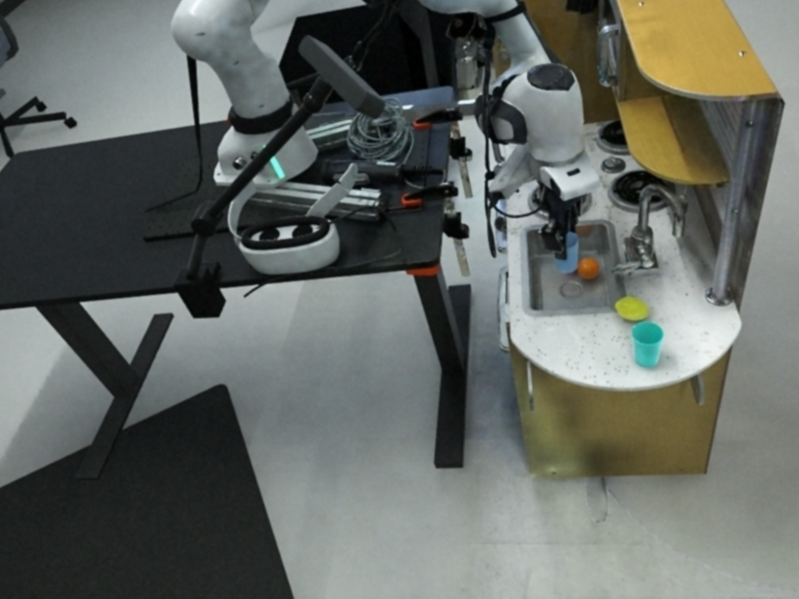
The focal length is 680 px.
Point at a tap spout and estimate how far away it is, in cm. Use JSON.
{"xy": [679, 222], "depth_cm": 113.1}
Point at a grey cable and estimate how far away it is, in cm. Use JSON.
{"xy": [400, 129], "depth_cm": 142.8}
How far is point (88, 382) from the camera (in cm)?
215.5
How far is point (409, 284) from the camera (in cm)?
218.9
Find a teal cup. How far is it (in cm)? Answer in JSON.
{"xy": [643, 349], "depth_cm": 108.6}
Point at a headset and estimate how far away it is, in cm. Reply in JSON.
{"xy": [308, 242], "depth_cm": 120.0}
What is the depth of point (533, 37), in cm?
110.2
